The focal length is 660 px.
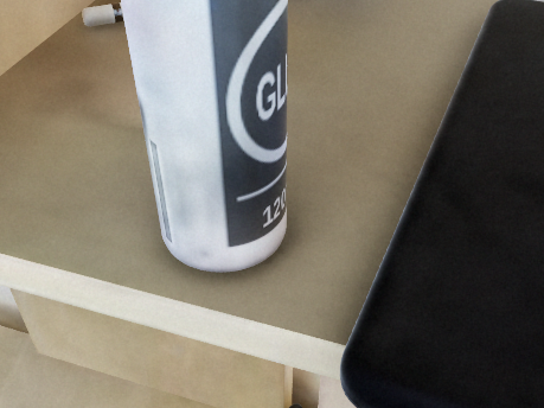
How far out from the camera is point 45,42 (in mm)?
328

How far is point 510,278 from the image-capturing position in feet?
0.63

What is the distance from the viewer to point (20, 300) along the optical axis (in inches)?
27.39

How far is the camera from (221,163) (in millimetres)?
181

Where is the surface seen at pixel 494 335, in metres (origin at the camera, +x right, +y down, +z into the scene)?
(0.060, 0.036, 0.176)

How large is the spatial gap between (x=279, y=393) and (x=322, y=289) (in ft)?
1.53

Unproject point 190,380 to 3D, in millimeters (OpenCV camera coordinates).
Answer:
(-86, 185, 684)

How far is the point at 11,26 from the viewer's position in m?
0.30

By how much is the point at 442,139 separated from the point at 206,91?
11.1 centimetres

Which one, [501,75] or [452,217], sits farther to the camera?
[501,75]

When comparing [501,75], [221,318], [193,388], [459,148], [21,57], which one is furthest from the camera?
[193,388]

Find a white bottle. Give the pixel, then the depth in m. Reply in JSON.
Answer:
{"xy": [181, 59], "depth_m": 0.161}

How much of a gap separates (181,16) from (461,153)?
0.407 ft

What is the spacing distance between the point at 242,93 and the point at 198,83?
0.01 m

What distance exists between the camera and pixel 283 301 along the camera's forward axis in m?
0.20

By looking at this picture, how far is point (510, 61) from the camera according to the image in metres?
0.29

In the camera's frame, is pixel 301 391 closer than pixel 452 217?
No

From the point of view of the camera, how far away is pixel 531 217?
21.2 centimetres
